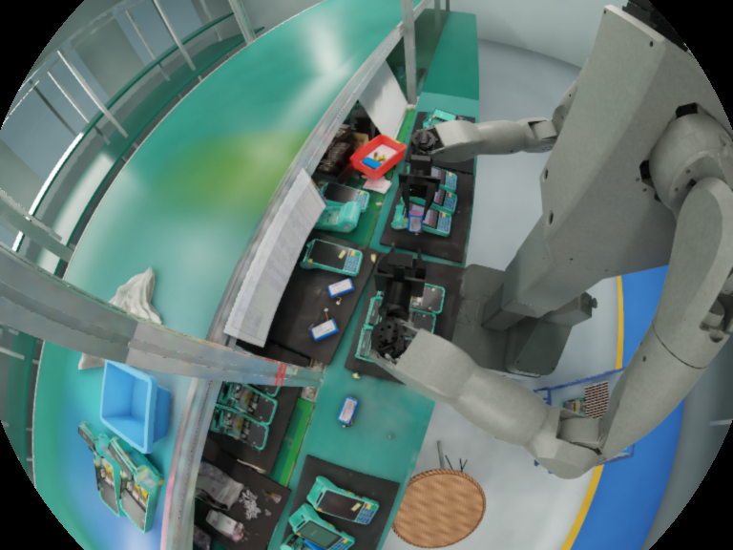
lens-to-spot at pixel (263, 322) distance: 427 mm.
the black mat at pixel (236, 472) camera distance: 565 mm.
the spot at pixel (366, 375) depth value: 661 mm.
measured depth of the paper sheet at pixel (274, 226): 403 mm.
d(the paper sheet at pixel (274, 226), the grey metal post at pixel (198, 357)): 231 mm.
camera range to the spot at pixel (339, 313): 718 mm.
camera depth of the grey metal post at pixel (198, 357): 248 mm.
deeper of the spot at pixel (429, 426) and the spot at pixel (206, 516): The spot at pixel (429, 426).
